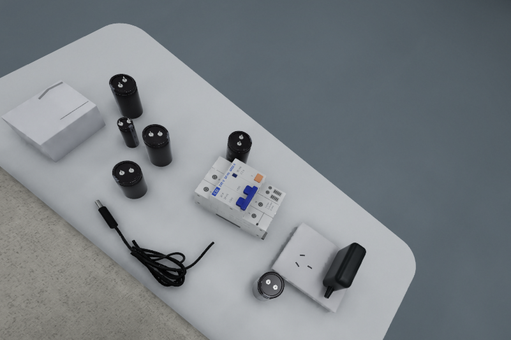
**Please check if the black cylinder at 122,170's width goes beyond 78 mm. Answer yes or no.**
No.

**What length does the black cylinder at 122,170 have (millimeters)? Tell me briefly.**
Roughly 53 mm.

**Set the gripper width for the white carton: how wide is it (millimeters)? Tell me briefly.**
Somewhere near 84 mm.

**Looking at the white circuit breaker at 248,209, how wide is it (millimeters)? Answer in a sentence.**
That'd be about 100 mm.

**Measure how far the white circuit breaker at 248,209 and the white square block at 299,261 are from each other. Give it in millimeters. Tell me briefly.**
Roughly 93 mm.

